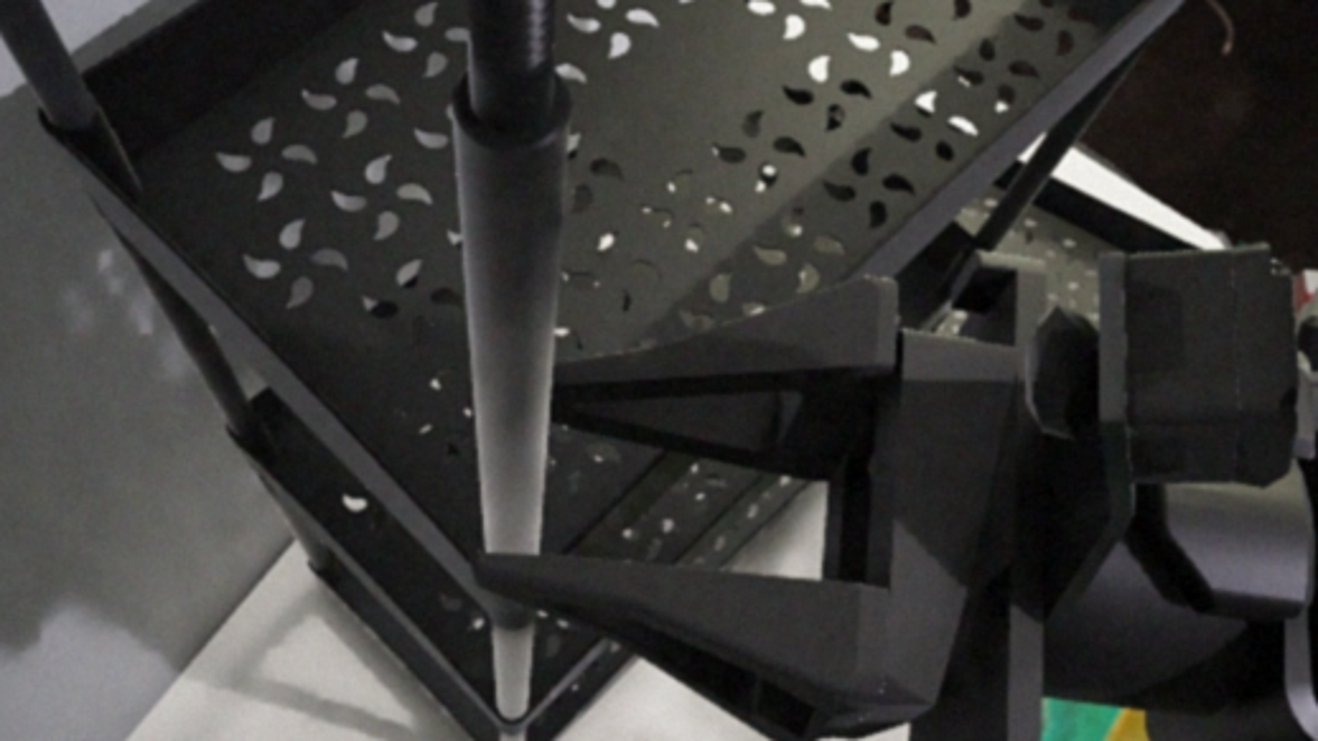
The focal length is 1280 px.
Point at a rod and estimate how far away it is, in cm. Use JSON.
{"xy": [494, 138], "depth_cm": 13.2}
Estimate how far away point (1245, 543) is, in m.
0.227
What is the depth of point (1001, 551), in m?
0.225
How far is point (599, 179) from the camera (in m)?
0.408
